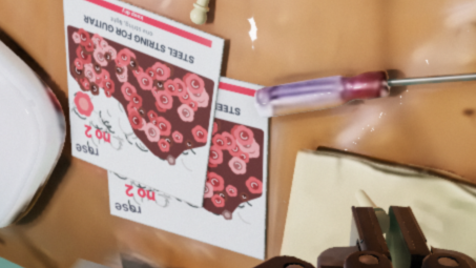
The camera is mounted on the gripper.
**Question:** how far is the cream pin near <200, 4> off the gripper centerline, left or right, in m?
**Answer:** 0.071m to the left or so.

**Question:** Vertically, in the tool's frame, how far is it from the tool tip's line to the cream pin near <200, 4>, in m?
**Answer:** Around 0.071m up, I think.

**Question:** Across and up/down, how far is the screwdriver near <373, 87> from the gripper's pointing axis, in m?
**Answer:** Shift 0.005m to the right and 0.038m up.

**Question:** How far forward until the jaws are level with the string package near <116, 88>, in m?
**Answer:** 0.117m in the pointing direction.

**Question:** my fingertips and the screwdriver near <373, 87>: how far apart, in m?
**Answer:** The gap is 0.073m.

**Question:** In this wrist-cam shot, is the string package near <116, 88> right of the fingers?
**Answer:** nope

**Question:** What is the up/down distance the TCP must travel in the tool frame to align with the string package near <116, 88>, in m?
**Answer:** Nudge it 0.029m up.

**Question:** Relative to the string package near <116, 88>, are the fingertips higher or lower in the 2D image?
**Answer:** In the 2D image, the fingertips appear lower than the string package near <116, 88>.

